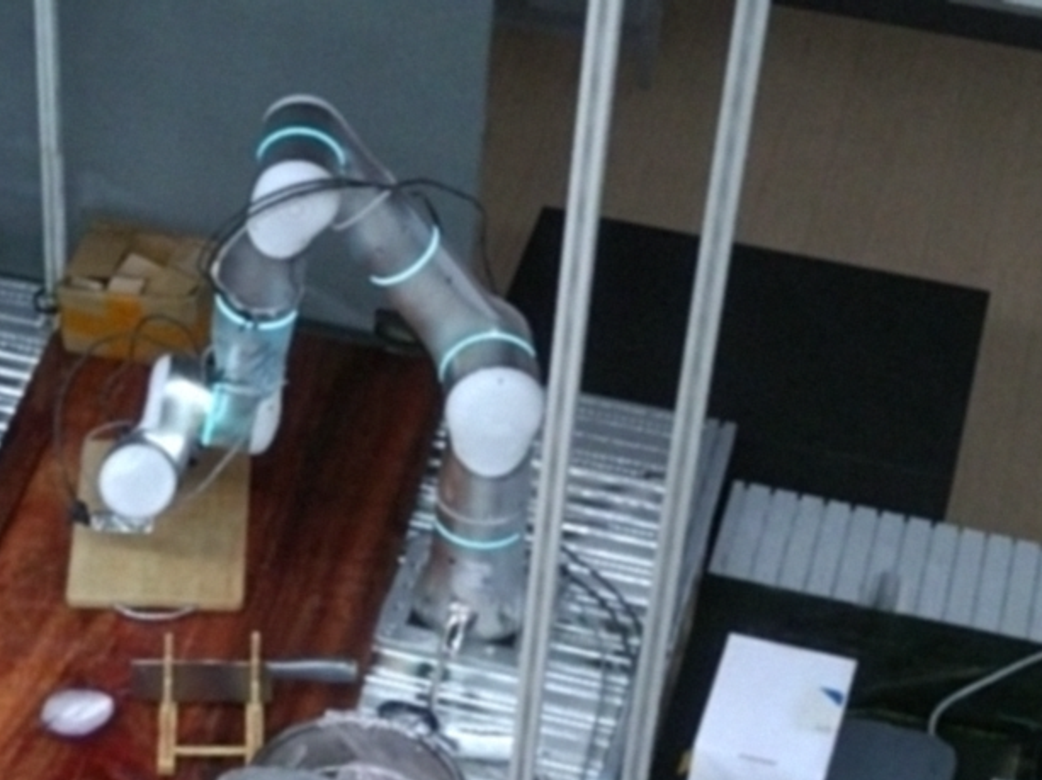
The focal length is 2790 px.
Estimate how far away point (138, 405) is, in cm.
406.8
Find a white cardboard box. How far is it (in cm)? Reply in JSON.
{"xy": [798, 704], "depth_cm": 355.9}
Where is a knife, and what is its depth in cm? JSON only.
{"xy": [221, 675], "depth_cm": 356.7}
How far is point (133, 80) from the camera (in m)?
4.013
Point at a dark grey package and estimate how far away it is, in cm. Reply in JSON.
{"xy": [903, 772], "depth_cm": 365.8}
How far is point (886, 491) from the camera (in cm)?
417.4
